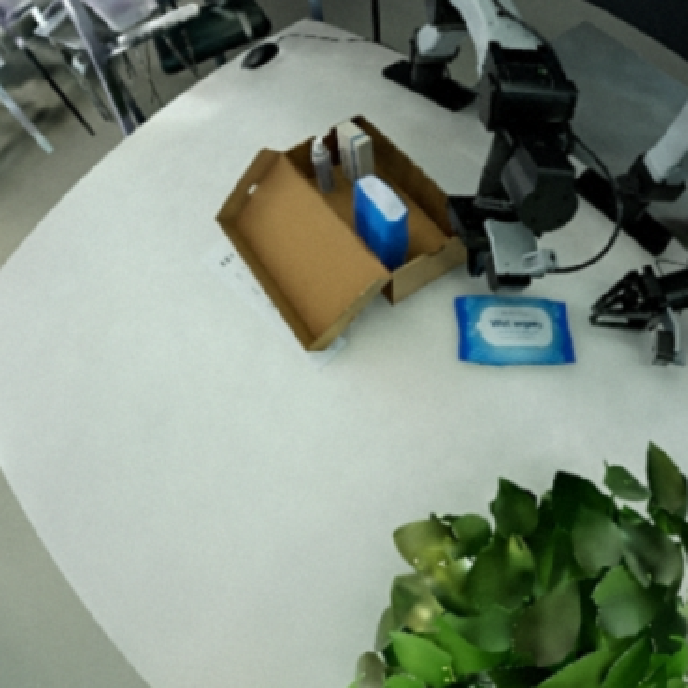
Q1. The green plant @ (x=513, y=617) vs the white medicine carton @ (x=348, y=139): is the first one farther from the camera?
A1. no

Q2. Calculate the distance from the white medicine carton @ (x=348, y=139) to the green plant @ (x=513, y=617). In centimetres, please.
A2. 65.6 cm

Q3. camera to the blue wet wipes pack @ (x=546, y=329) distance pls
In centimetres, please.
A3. 62.1 cm

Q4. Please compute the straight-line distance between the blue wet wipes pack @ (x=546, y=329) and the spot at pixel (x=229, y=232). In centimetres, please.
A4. 51.6 cm

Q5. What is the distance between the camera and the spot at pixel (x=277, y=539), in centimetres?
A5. 57.4 cm

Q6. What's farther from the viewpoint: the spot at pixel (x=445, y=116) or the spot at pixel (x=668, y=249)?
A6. the spot at pixel (x=445, y=116)

